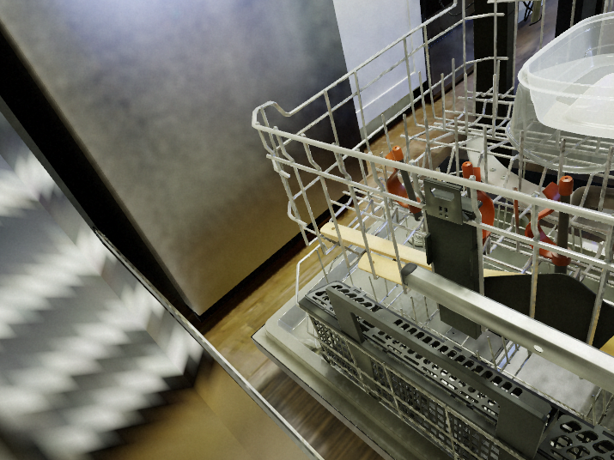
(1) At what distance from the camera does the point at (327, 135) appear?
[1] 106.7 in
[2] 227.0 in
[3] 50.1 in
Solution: 3
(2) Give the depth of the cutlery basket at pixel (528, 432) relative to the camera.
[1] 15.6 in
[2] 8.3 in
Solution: 1
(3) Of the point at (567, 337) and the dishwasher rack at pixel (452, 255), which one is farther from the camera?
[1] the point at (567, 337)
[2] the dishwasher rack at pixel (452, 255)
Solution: 2
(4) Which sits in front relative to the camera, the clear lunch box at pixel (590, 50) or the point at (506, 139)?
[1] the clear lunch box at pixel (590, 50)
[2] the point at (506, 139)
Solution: 1
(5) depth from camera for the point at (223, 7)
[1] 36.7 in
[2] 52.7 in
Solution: 1
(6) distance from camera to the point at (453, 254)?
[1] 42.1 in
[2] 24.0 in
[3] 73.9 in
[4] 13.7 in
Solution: 4
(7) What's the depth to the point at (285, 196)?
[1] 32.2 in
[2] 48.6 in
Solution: 2
